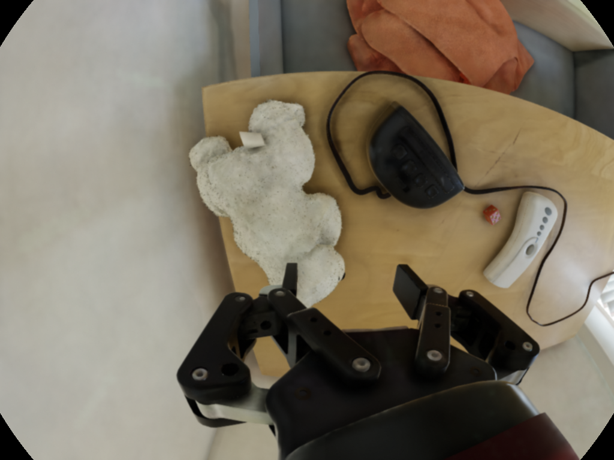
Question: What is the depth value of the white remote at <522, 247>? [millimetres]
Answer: 210 millimeters

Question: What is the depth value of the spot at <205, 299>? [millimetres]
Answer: 363 millimeters

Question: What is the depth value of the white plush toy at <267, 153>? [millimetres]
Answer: 176 millimeters

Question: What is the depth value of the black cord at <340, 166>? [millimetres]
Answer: 228 millimeters

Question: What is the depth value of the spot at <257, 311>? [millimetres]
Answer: 107 millimeters

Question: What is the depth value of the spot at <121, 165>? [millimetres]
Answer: 184 millimeters

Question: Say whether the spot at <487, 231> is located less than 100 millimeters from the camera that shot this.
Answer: no

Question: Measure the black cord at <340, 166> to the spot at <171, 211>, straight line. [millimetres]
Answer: 211 millimeters

